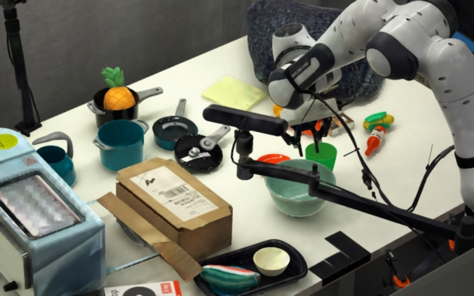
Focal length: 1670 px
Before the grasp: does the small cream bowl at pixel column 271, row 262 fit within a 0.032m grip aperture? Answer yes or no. no
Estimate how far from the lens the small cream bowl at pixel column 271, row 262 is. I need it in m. 3.79m
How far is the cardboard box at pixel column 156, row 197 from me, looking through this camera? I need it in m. 3.79m
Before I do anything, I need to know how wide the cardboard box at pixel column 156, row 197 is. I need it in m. 0.29m
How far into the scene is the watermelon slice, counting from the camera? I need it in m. 3.67m
